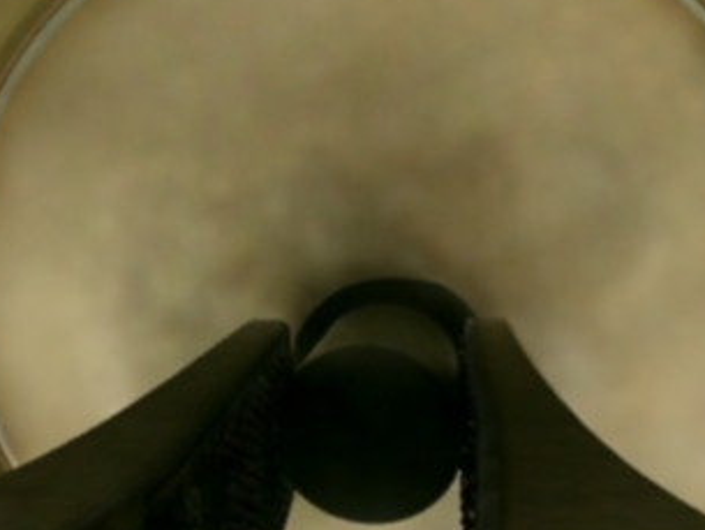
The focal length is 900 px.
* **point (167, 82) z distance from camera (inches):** 5.0
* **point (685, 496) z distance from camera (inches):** 5.5
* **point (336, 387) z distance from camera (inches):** 4.2
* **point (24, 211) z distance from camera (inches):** 5.4
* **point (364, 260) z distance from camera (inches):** 4.9
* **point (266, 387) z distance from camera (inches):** 4.1
